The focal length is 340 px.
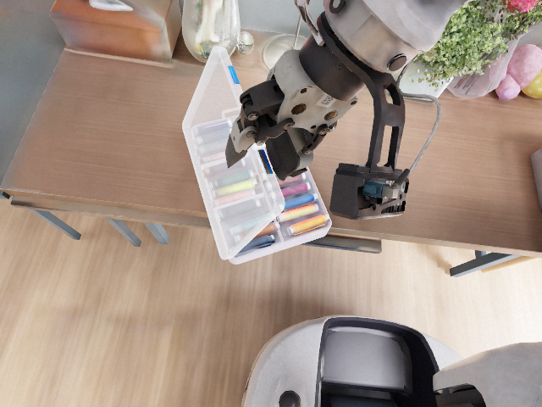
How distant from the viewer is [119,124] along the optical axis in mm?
577

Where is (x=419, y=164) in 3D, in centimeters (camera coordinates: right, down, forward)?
(25.8, -6.7, 59.0)

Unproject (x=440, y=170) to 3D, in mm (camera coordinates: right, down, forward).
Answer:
(294, -56, 588)

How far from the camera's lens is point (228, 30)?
55.7 cm

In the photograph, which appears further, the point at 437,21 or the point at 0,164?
the point at 0,164

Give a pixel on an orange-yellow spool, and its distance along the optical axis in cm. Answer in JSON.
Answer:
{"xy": [306, 225], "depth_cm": 48.4}

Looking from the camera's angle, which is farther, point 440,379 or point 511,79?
point 511,79

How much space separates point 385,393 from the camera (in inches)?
38.45

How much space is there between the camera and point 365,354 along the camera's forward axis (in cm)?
91.3

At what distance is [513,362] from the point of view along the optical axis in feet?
0.996

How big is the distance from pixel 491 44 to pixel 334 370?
2.599 ft

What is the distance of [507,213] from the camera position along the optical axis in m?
0.565

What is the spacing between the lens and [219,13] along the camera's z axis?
0.522 metres

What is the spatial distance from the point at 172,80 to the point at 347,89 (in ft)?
1.508

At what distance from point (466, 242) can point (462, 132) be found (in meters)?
0.215

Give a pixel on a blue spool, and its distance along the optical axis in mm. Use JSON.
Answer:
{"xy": [301, 203], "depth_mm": 498}

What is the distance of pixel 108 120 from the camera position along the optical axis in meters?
0.578

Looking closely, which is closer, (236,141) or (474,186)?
(236,141)

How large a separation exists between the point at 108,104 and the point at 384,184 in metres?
0.536
